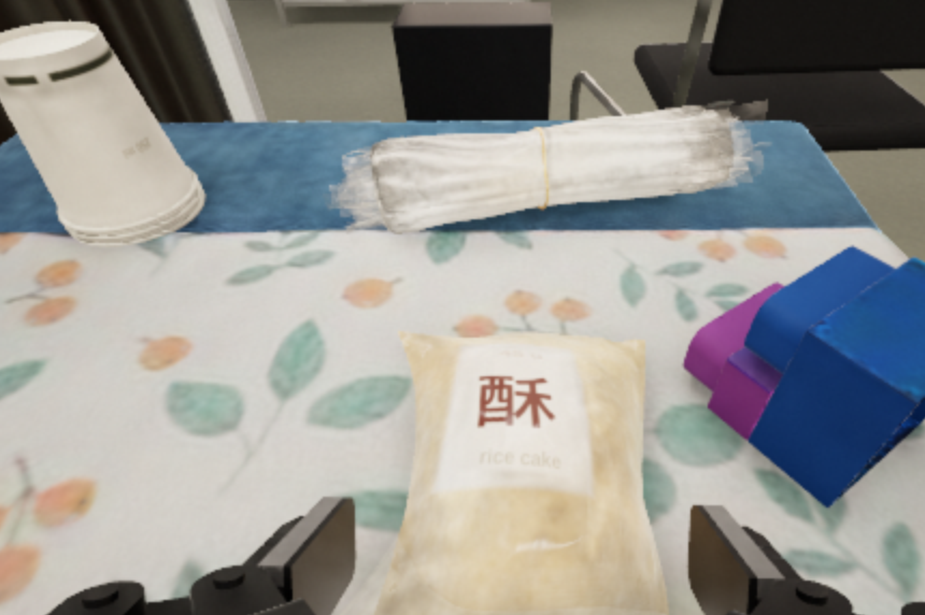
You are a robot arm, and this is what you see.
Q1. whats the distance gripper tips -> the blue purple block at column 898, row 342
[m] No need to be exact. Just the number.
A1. 0.13

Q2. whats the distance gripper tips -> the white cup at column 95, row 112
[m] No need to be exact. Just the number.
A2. 0.30

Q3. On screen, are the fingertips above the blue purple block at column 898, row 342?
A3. no

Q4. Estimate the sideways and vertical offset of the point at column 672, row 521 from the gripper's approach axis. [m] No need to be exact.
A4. 0.05 to the right and 0.02 down

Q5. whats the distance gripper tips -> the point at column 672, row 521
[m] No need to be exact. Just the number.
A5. 0.08

